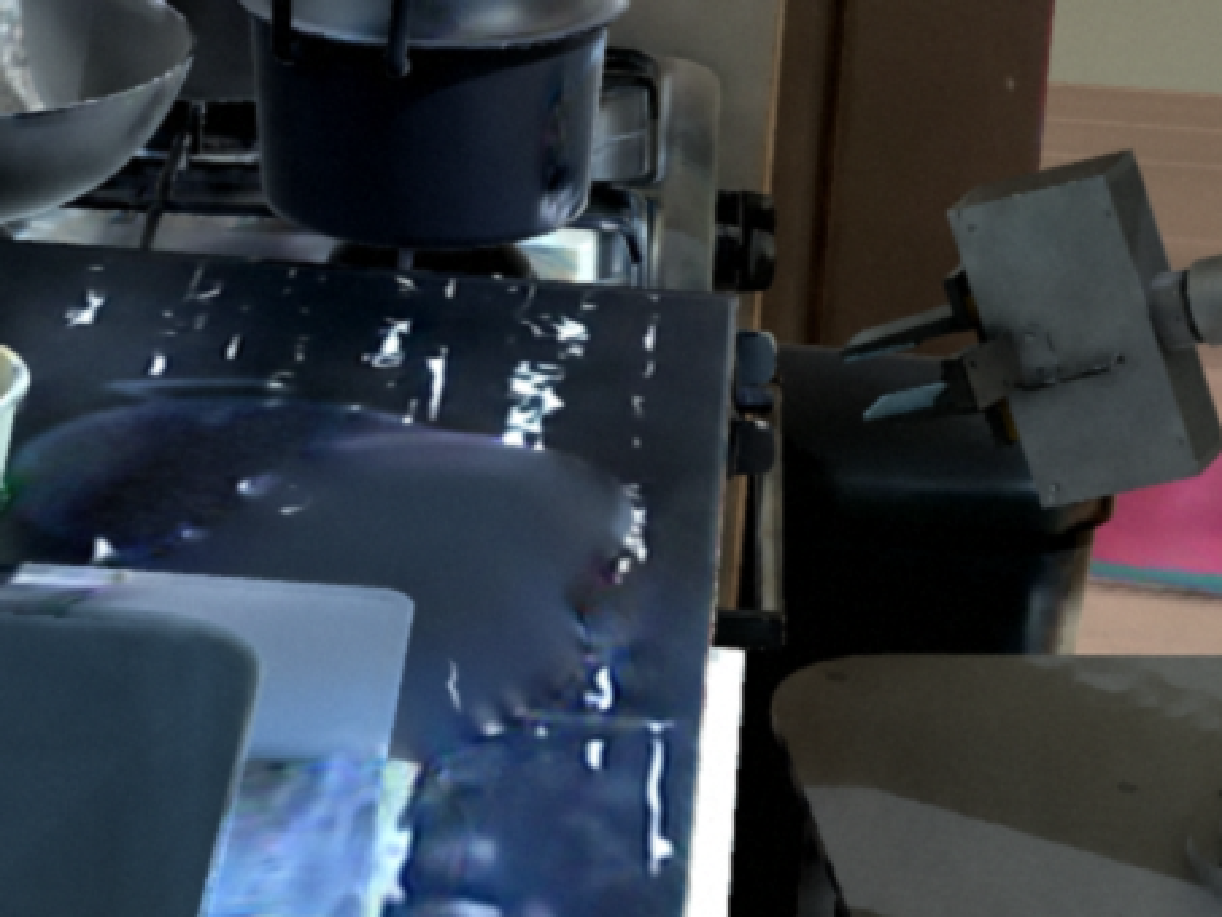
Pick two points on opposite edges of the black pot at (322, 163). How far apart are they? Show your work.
Real size: about 15.8 cm
Edge pixels: (256, 111), (592, 142)
Size in the image = sqrt((592 - 256)^2 + (142 - 111)^2) = 337 px
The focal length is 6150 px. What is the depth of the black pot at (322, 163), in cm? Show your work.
Depth = focal length * real size / size in the image = 6150 * 15.8 / 337 = 288.3 cm
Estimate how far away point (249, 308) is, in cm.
271.8
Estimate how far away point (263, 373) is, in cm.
264.8
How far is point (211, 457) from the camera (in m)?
2.555
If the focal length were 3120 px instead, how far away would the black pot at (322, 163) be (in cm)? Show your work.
Depth = focal length * real size / size in the image = 3120 * 15.8 / 337 = 146.3 cm
